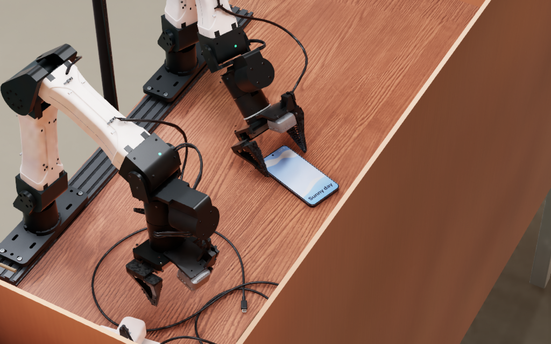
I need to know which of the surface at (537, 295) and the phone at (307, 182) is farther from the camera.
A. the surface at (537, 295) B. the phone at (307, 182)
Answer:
A.
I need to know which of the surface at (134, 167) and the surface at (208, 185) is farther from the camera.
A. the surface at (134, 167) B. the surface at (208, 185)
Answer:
B.
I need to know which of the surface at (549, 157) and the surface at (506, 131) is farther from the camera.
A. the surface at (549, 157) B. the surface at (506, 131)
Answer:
A.
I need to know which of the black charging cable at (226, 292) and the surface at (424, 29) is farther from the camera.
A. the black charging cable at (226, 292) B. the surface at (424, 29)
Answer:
B.
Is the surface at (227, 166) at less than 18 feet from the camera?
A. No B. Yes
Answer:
B.
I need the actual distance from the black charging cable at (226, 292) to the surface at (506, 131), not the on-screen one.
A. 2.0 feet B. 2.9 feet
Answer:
A.
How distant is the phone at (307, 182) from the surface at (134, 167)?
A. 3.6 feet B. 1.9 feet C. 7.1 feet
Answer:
B.
